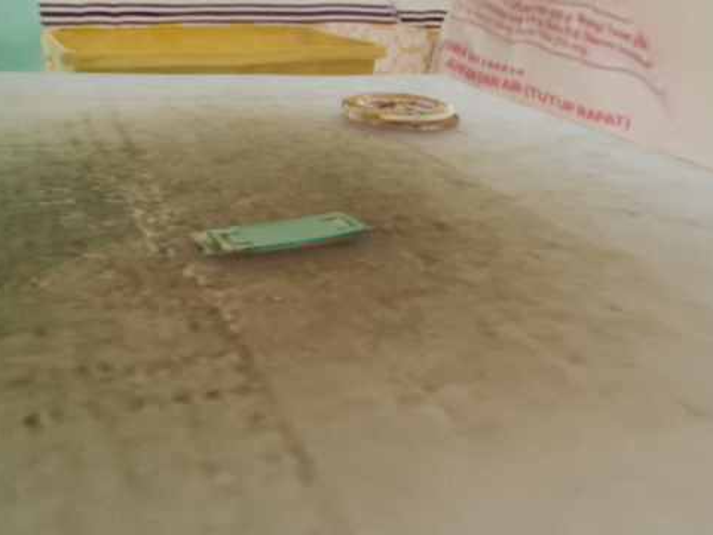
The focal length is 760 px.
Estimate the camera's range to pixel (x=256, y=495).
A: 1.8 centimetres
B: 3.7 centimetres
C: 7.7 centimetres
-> C
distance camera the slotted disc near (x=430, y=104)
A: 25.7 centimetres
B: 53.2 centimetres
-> A
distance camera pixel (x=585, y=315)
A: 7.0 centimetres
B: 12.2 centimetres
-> B
